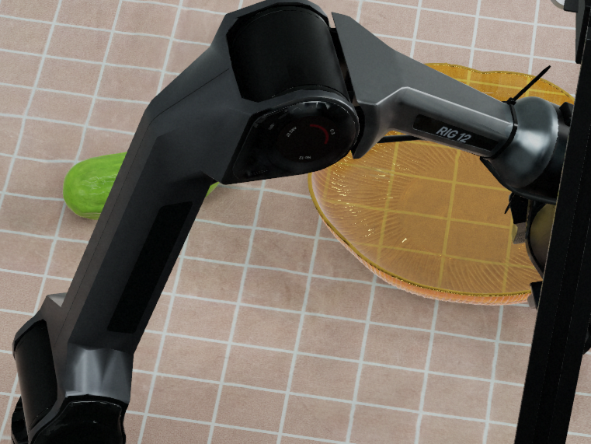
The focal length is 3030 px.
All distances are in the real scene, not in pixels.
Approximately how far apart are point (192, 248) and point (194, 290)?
0.043 m

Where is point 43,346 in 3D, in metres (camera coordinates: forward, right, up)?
(1.936, -0.161, -0.079)

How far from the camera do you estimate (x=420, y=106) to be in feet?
5.877

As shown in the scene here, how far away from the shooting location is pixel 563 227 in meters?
1.684

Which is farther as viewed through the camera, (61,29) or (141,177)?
(61,29)

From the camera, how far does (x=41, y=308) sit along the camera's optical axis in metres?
1.947

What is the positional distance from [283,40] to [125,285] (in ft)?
0.633

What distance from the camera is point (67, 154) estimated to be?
2292 mm

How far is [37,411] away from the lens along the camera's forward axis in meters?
1.907

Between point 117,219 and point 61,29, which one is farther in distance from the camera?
point 61,29

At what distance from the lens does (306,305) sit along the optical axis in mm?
2199

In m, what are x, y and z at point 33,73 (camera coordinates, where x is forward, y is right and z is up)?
(2.357, -0.204, 0.115)

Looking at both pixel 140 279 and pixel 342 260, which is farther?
pixel 342 260

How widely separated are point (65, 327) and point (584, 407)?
1.428 feet

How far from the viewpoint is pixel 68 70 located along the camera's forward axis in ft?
7.751

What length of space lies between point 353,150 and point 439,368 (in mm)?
409

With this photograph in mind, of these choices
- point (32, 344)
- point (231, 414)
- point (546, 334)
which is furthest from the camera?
point (231, 414)

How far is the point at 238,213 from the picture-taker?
2262mm

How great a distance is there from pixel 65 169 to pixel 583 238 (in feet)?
2.216

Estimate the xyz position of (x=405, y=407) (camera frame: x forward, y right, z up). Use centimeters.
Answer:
(213.7, 7.7, -13.1)

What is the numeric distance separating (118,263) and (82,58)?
55.5 cm

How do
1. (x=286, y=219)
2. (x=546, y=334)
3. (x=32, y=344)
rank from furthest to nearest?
(x=286, y=219)
(x=32, y=344)
(x=546, y=334)

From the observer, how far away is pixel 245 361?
215.7 cm
